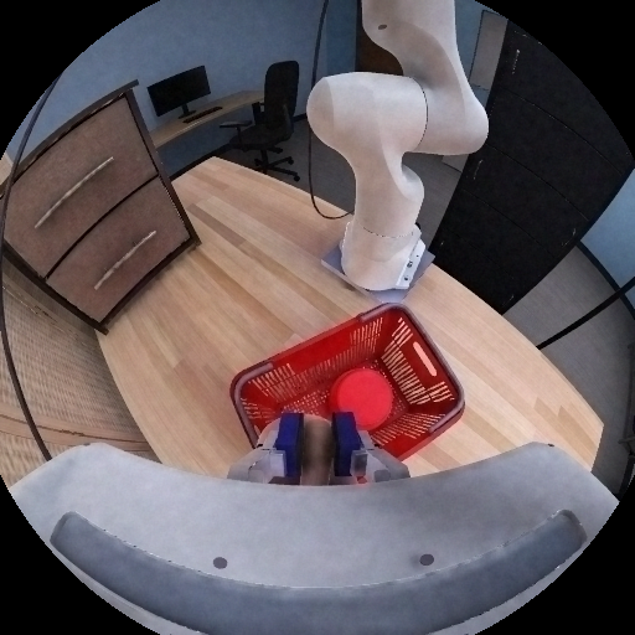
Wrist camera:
the red basket @ column 390, row 324 depth value - 381mm.
the brown drawer chest @ column 113, row 197 depth value - 333mm.
the red bowl @ column 352, row 392 depth value - 382mm.
the spot at column 416, row 185 depth value - 302mm.
the spot at column 475, row 252 depth value - 660mm.
the spot at column 537, row 273 depth value - 514mm.
